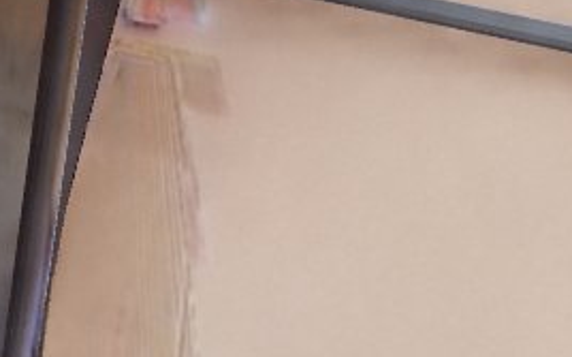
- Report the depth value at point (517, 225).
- 84 cm
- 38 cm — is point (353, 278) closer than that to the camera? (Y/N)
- N
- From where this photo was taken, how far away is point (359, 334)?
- 87 cm
